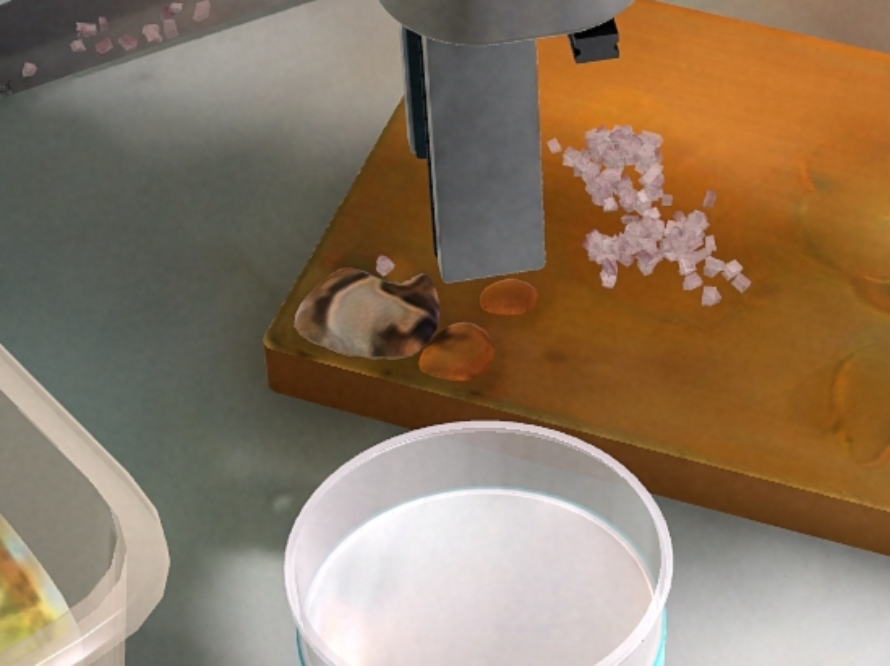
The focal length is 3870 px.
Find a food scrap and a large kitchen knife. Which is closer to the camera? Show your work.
Food scrap: pixel (378, 315), depth ≈ 80.6 cm
Large kitchen knife: pixel (136, 2), depth ≈ 90.5 cm
Depths: 80.6 < 90.5
Closer to the camera: food scrap
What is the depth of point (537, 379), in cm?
80.0
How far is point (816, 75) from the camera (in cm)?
86.9
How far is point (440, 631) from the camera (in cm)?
72.2
